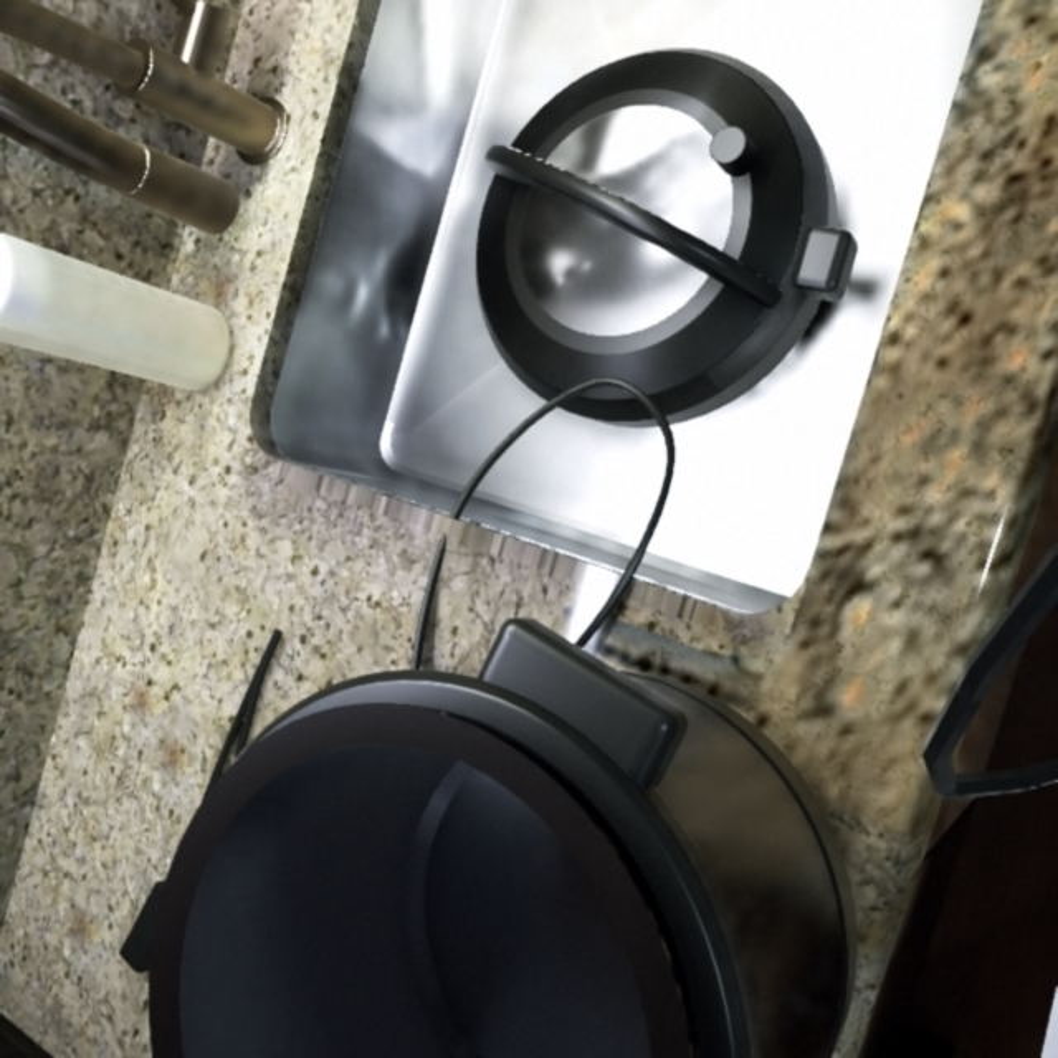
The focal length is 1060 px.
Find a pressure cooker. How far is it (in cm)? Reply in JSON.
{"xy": [769, 913], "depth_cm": 41.1}
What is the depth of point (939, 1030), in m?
1.280
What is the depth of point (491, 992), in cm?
56.1
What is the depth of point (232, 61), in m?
0.782
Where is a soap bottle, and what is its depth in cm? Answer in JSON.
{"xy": [100, 300], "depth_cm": 65.9}
